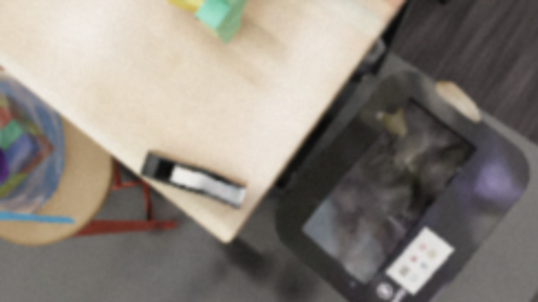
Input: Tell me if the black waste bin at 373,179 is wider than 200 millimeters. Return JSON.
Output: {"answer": true}
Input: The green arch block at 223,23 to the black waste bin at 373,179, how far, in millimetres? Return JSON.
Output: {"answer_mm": 625}
